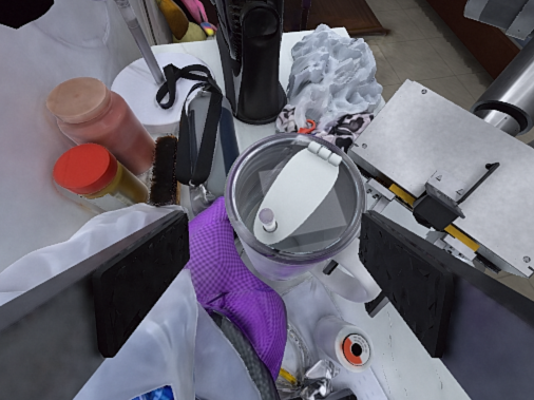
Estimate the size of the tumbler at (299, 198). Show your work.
Physical size ~ 9.9 cm
Edge pixels: (225, 198), (366, 198)
Size in pixels = 366 - 225 = 141 px
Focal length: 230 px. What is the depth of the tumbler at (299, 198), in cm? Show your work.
Distance = focal length * physical size / size in pixels = 230 * 9.9 / 141 = 16.1 cm
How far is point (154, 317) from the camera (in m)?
0.156
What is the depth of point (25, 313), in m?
0.039
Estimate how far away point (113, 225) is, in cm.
28.3
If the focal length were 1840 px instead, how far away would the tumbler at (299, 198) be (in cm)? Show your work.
Distance = focal length * physical size / size in pixels = 1840 * 9.9 / 141 = 129.2 cm
